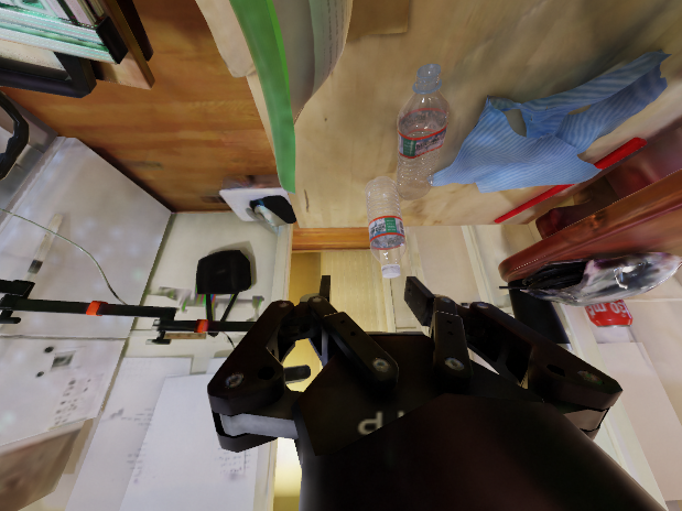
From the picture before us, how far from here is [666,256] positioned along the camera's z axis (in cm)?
37.6

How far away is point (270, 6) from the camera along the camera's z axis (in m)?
0.08

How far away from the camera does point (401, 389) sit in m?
0.07

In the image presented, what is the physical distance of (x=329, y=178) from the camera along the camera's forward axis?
416 mm

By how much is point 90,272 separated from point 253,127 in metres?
1.37

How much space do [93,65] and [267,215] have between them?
4.667 ft

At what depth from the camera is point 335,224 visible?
1.883 ft

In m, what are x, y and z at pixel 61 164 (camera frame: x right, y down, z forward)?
(-1.583, -0.517, 1.155)

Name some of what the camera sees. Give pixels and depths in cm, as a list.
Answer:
- plastic bag (556, 284): 44.8 cm
- blue striped cloth (491, 169): 37.4 cm
- clear water bottle (377, 193): 39.1 cm
- red long stick (621, 152): 36.0 cm

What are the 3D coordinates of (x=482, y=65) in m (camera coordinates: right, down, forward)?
(0.169, -0.228, 0.251)

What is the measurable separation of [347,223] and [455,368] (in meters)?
0.52

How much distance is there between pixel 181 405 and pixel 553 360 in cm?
196.2

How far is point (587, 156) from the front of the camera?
15.02 inches

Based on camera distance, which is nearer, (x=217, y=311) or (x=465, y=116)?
(x=465, y=116)

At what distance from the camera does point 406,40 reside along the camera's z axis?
22.8 centimetres

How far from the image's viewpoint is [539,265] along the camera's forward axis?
462mm

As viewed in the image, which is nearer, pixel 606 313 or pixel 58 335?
pixel 606 313

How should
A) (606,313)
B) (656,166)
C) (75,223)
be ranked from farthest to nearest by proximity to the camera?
(75,223) > (606,313) > (656,166)
